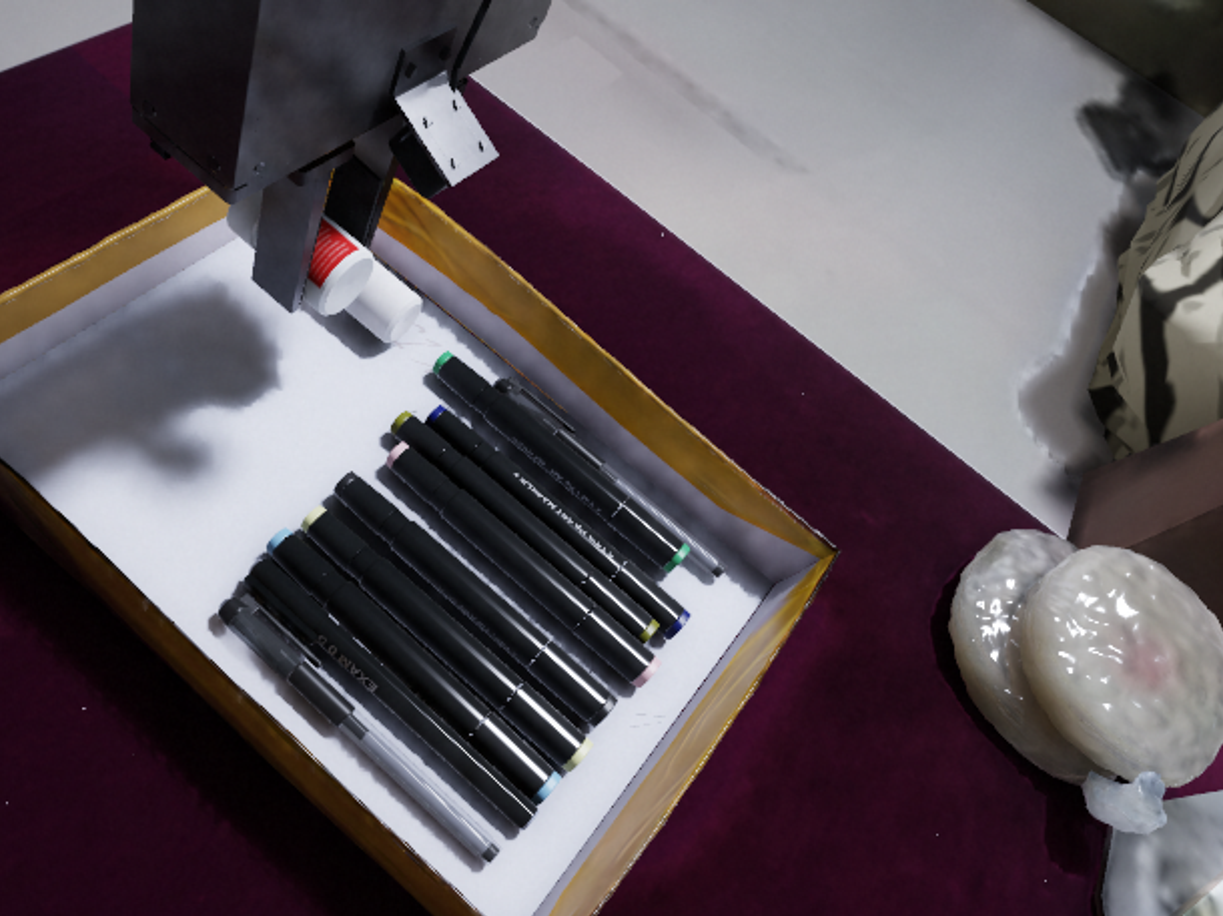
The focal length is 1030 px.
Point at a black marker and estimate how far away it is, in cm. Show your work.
Location: (652, 604)
Endpoints: (475, 448), (681, 628)
Span in pixels = √((681 - 475)² + (628 - 448)²) = 274 px
Physical span ≈ 12.2 cm
Distance from the camera = focal length × physical span / span in pixels = 1030 × 12.2 / 274 = 45.9 cm
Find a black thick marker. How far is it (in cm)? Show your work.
Location: (438, 574)
Endpoints: (387, 519), (607, 715)
Span in pixels = √((607 - 387)² + (715 - 519)²) = 295 px
Physical span ≈ 12.2 cm
Distance from the camera = focal length × physical span / span in pixels = 1030 × 12.2 / 295 = 42.6 cm
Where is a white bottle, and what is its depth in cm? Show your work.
Location: (323, 287)
Endpoints: (330, 314), (348, 233)
Span in pixels = √((348 - 330)² + (314 - 233)²) = 83 px
Physical span ≈ 3.4 cm
Distance from the camera = focal length × physical span / span in pixels = 1030 × 3.4 / 83 = 42.2 cm
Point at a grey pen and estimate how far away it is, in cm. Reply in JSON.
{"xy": [696, 552], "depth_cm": 48.4}
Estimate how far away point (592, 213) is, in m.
0.606
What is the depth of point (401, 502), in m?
0.460
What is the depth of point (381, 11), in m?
0.300
